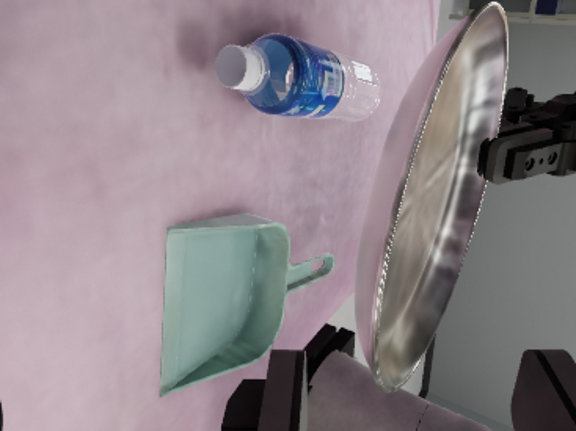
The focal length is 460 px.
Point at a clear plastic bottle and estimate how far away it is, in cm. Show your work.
Pixel: (305, 90)
Edge pixels: (305, 118), (318, 45)
Span in pixels = sqrt((318 - 305)^2 + (118 - 45)^2) = 74 px
Physical span: about 6.0 cm
Distance from the camera = focal length * physical span / span in pixels = 460 * 6.0 / 74 = 37.3 cm
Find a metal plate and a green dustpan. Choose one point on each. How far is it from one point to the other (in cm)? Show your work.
Metal plate: at (418, 245), depth: about 19.9 cm
Green dustpan: at (223, 289), depth: about 41.7 cm
Offset in the image plane: about 14.6 cm
Depth offset = 41.7 - 19.9 = 21.8 cm
Distance = sqrt(offset in the image plane^2 + depth offset^2) = sqrt(14.6^2 + 21.8^2) = 26.2 cm
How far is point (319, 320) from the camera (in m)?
0.618
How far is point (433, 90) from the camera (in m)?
0.111
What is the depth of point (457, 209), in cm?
23.0
